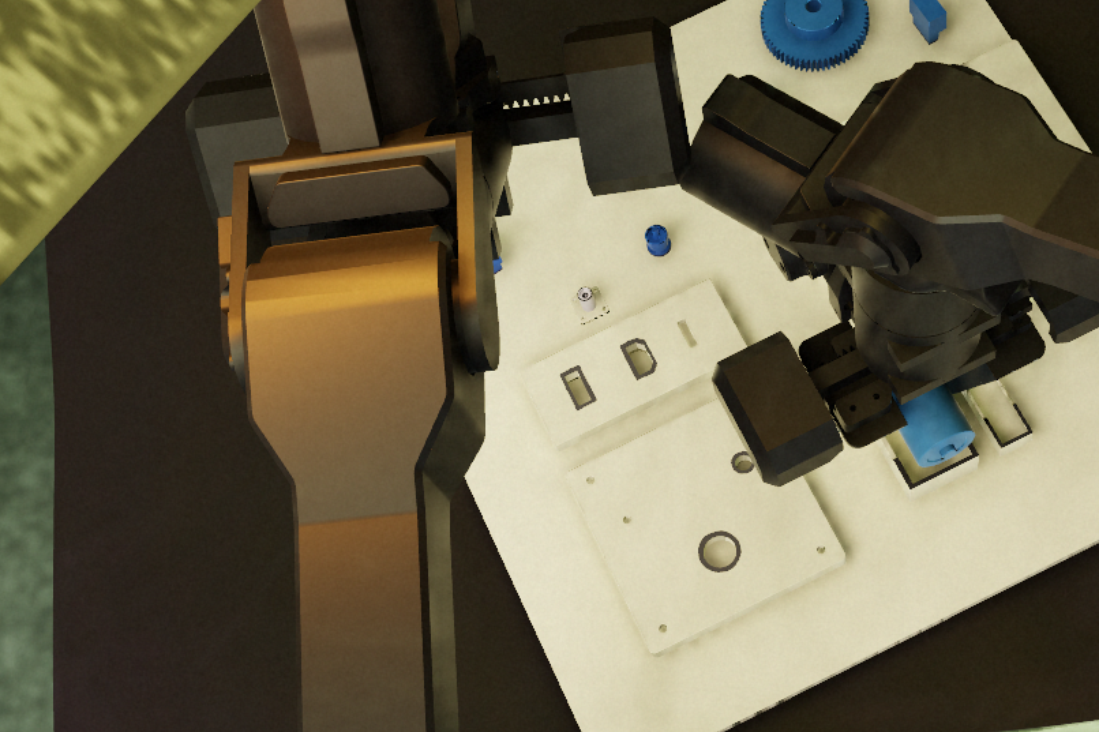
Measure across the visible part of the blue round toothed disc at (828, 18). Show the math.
Real size ≈ 6.2 cm
Endpoints: (761, 27), (868, 14)
Size in the image = √((868 − 761)² + (27 − 14)²) = 108 px
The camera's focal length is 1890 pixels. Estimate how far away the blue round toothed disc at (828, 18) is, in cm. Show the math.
Depth = focal length × real size ÷ size in the image = 1890 × 6.2 ÷ 108 = 108.5 cm
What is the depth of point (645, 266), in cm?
104.7
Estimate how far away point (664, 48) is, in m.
0.700
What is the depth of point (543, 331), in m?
1.039
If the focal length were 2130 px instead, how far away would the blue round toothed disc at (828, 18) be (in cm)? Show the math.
Depth = focal length × real size ÷ size in the image = 2130 × 6.2 ÷ 108 = 122.3 cm
